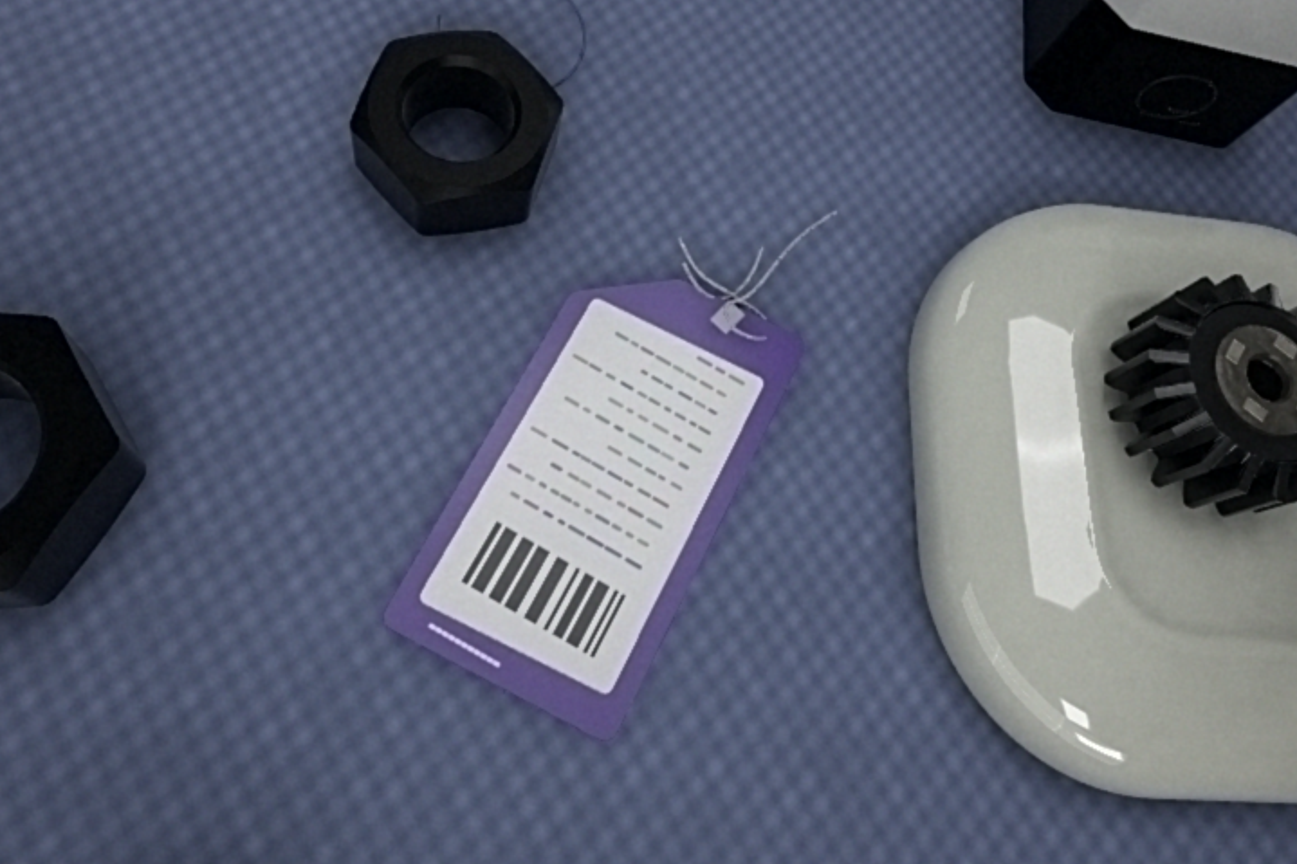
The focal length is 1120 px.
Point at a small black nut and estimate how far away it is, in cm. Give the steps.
Location: (450, 197)
Edges: (416, 230), (491, 30)
Apparent size = √((491 - 416)² + (230 - 30)²) = 214 px
Physical size ≈ 5.2 cm
Depth = focal length × physical size / apparent size = 1120 × 5.2 / 214 = 27.2 cm
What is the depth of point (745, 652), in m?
0.247
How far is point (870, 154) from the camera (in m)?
0.304
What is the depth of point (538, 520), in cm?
24.8
